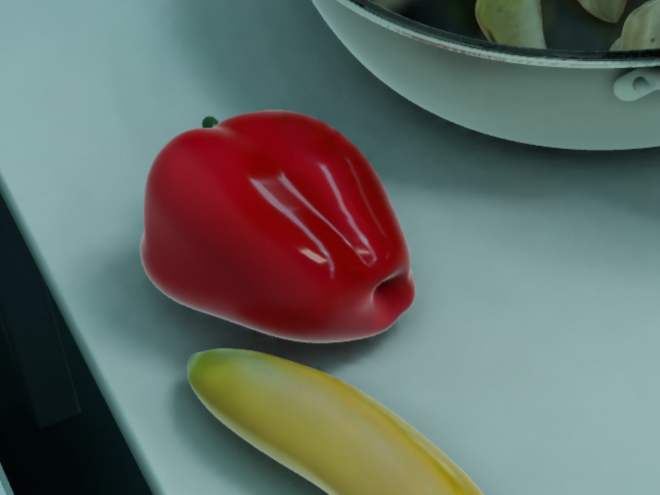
Question: i need the depth for the pale green food @ 508,22
Answer: 789 millimetres

Question: how far apart the red bell pepper @ 275,218 and the yellow banana @ 314,423
Answer: 73 millimetres

Question: How big is the depth gap between point 617,177 and the yellow banana @ 314,423?
Answer: 117 millimetres

